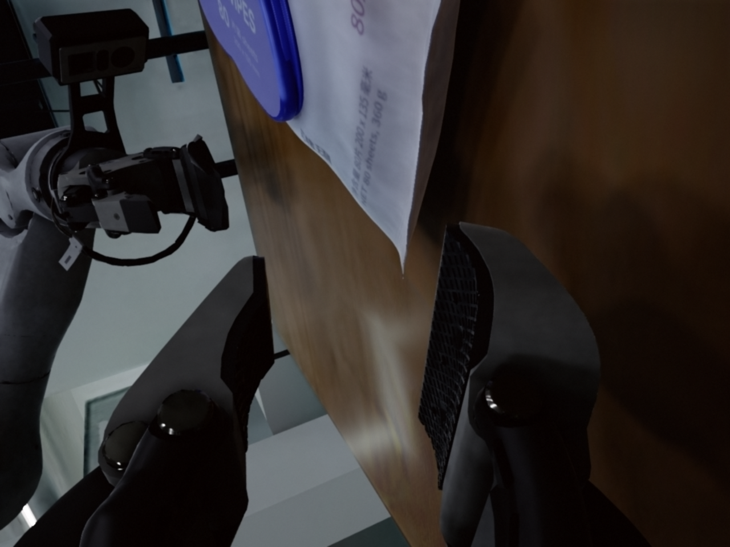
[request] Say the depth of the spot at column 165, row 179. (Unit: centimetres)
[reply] 41.3 cm
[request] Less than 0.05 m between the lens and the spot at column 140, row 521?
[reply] No
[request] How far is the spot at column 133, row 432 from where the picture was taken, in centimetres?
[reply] 8.8 cm
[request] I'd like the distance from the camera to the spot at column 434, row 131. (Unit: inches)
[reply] 6.5 in
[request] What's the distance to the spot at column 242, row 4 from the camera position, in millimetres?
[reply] 209 mm
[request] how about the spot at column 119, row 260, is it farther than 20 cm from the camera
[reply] Yes
